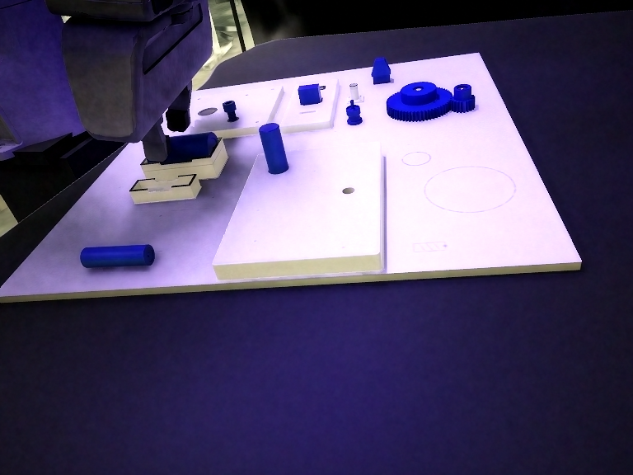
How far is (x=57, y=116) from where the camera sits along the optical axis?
0.570 metres

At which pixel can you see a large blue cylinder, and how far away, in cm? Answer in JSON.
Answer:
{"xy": [197, 149], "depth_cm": 43.5}

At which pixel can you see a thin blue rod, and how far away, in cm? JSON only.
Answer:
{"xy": [91, 258], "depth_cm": 35.1}

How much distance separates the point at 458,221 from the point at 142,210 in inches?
9.94

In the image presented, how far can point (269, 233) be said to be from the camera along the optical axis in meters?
0.334

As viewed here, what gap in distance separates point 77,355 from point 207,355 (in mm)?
83

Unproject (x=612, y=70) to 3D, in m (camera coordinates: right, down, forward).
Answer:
(0.292, -0.165, 0.499)

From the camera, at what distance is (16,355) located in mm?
309

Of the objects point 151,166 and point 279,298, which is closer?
point 279,298

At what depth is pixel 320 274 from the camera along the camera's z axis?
31.2cm

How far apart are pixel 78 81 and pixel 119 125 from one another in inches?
1.36

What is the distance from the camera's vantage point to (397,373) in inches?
9.87

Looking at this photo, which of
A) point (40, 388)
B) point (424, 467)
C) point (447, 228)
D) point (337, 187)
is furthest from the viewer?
point (337, 187)

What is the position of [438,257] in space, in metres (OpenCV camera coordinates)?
(0.074, 0.012, 0.307)

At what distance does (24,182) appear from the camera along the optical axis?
2.007 feet

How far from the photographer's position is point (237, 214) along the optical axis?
0.360m

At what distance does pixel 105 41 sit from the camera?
30.8cm

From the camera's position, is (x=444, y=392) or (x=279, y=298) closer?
(x=444, y=392)

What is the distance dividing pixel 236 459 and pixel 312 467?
1.39 inches

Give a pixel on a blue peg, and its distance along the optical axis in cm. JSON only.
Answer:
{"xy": [269, 129], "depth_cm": 38.2}
